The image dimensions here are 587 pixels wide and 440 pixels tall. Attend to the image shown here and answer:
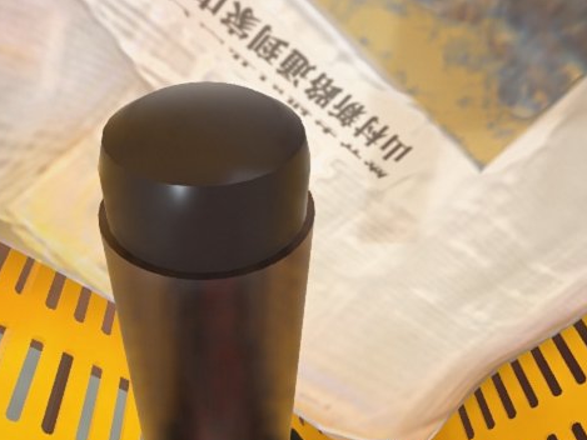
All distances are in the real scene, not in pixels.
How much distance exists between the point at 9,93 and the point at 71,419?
0.125m

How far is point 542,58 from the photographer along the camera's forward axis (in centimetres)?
20.9

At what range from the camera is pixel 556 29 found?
202 mm

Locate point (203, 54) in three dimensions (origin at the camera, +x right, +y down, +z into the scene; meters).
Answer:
(-0.033, -0.060, 0.193)

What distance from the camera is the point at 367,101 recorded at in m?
0.212

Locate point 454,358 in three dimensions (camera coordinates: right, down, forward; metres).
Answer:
(0.091, 0.079, 0.320)

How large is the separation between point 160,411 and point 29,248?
0.537ft

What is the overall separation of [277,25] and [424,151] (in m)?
0.083

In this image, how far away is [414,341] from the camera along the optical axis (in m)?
0.305

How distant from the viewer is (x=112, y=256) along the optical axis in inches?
2.01

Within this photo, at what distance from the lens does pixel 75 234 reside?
0.207 metres

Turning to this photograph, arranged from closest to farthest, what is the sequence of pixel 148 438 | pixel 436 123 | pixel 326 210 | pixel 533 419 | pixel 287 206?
1. pixel 287 206
2. pixel 148 438
3. pixel 436 123
4. pixel 326 210
5. pixel 533 419

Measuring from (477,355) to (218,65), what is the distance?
0.749ft

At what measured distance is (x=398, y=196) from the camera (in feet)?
0.800

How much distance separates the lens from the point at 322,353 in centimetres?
27.1

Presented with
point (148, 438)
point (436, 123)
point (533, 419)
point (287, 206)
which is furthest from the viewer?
point (533, 419)

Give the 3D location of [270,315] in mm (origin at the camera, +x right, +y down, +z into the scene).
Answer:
(-2, 10, 54)

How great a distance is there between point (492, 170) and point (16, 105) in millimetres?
194

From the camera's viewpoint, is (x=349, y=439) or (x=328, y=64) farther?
(x=349, y=439)

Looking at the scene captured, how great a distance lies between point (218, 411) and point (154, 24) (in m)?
0.158

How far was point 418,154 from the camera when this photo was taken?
0.756 ft

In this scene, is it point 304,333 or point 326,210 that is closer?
point 326,210

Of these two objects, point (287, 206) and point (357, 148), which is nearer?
point (287, 206)
